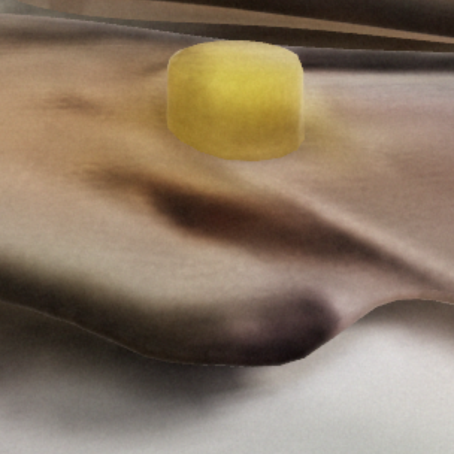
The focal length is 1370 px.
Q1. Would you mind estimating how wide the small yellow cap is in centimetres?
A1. Approx. 2.2 cm.

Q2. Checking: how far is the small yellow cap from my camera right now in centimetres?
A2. Approx. 21.9 cm.

